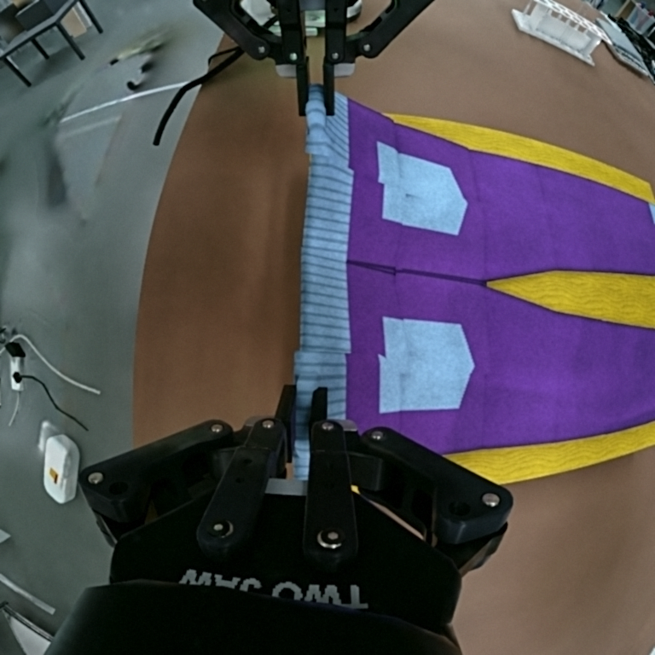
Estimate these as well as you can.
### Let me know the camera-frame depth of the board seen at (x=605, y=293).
That's 10.3 inches.

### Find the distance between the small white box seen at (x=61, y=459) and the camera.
Close to 36.1 inches.

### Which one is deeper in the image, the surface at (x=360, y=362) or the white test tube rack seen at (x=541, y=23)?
The white test tube rack seen at (x=541, y=23) lies farther out.

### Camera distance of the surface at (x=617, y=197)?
10.7 inches.

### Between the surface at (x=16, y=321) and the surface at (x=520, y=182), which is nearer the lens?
Going with the surface at (x=520, y=182).

